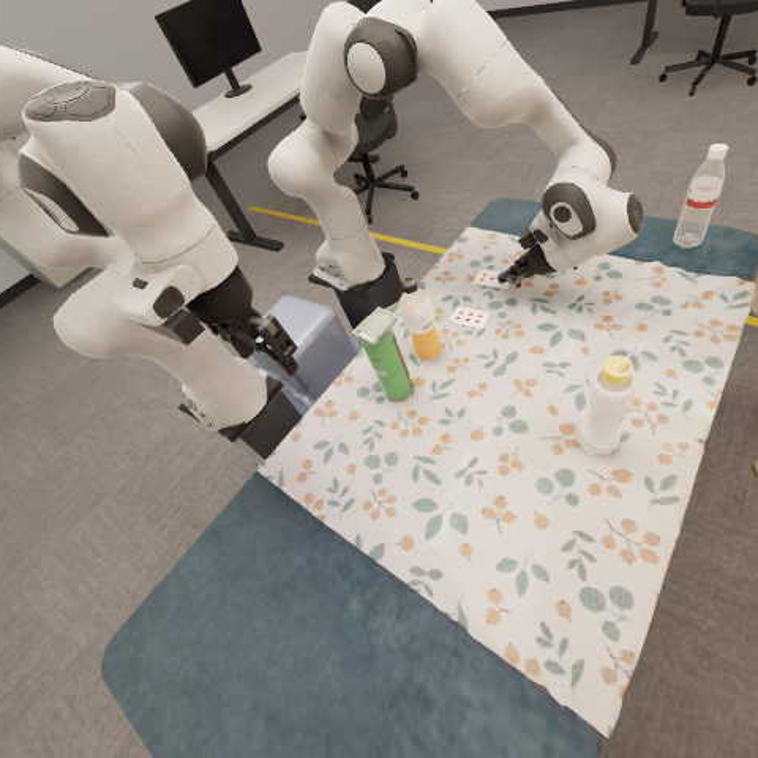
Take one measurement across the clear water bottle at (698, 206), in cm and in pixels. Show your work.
Physical size ≈ 19.5 cm
Edges: (685, 247), (714, 159)
Apparent size = √((714 - 685)² + (247 - 159)²) = 93 px
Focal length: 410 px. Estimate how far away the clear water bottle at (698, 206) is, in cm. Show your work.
Distance from the camera = focal length × physical size / apparent size = 410 × 19.5 / 93 = 86.0 cm
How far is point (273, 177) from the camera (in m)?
0.875
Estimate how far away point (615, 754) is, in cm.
102.1
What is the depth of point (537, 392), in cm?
82.4
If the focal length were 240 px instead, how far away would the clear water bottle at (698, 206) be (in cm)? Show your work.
Distance from the camera = focal length × physical size / apparent size = 240 × 19.5 / 93 = 50.3 cm
